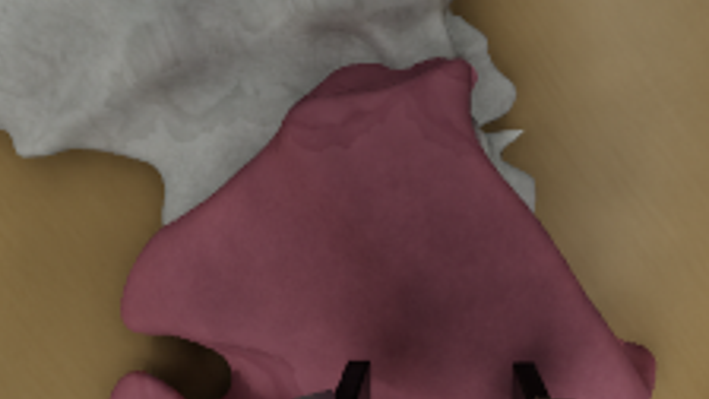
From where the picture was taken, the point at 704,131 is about 198 mm away.
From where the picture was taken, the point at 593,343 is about 157 mm away.
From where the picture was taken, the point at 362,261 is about 170 mm away.
